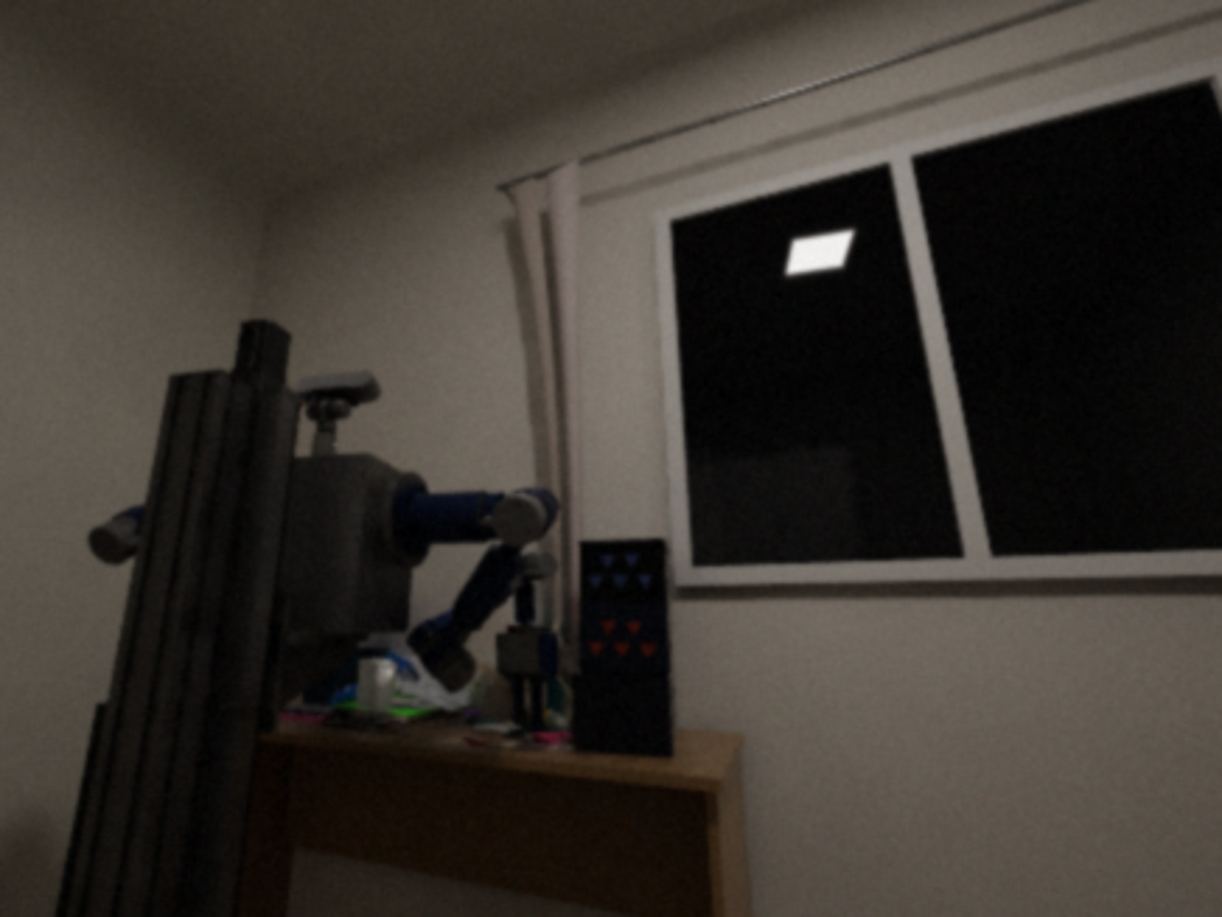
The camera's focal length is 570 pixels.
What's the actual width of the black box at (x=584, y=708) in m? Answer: I'd put it at 0.17 meters.
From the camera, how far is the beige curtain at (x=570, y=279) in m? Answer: 1.49 meters or so.
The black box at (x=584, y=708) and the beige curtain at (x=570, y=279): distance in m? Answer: It's about 1.04 meters.
